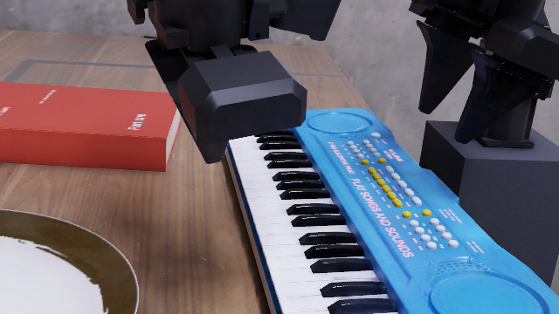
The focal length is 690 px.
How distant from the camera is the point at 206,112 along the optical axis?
1.130ft

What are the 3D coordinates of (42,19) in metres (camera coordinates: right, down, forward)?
(-0.425, -0.246, 1.234)

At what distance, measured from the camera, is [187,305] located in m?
0.450

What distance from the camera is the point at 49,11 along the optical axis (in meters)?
1.230

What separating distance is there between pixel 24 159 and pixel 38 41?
0.570 m

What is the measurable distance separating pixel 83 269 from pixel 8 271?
0.050m

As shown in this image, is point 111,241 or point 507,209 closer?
point 111,241

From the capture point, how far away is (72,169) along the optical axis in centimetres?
65.0

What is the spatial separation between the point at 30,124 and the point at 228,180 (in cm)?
19.6

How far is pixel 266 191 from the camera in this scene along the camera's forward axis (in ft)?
1.834

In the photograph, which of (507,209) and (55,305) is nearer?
(55,305)

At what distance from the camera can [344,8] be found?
127.9 cm

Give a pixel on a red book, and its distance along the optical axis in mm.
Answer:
[88,139], 645 mm

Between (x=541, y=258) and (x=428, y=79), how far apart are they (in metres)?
0.361

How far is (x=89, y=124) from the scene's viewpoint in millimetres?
668

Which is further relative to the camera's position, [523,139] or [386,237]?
[523,139]

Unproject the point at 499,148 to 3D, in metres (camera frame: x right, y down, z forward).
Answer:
(0.260, -0.010, 0.815)

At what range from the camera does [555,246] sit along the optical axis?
829mm
